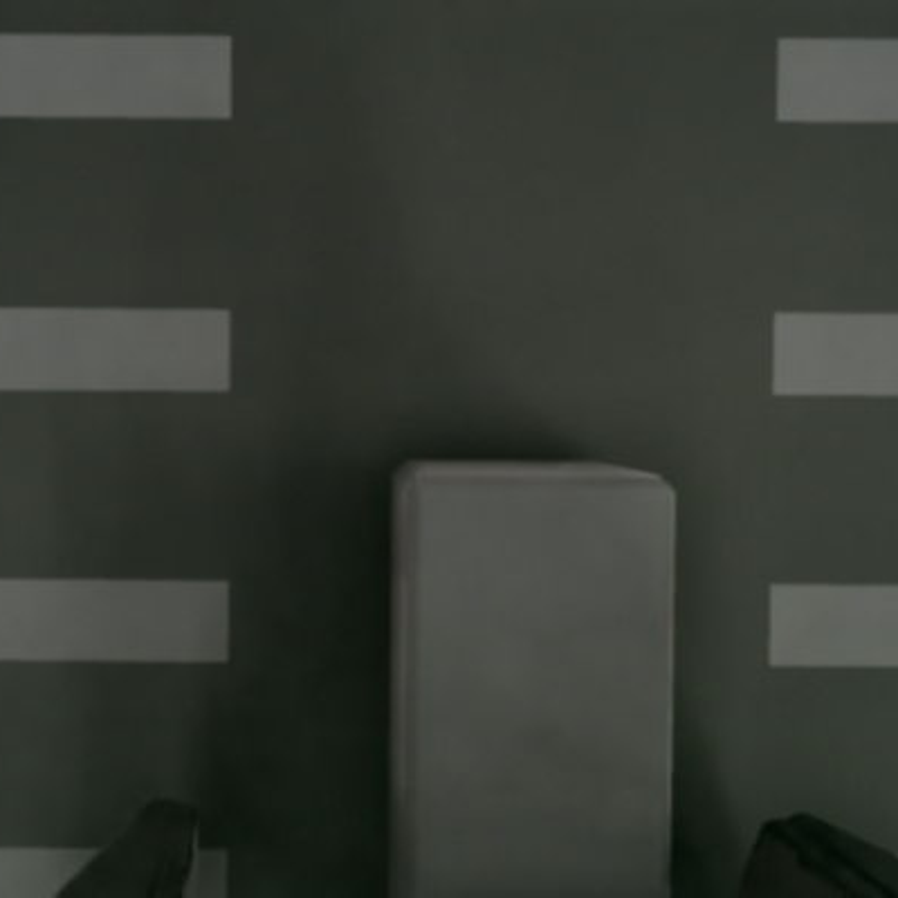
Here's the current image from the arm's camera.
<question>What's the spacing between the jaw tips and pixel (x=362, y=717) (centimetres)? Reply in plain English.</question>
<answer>Approximately 1.7cm.</answer>
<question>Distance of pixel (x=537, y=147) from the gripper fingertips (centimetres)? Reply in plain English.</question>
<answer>4.8cm away.</answer>
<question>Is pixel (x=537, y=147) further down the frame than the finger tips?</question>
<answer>No.</answer>
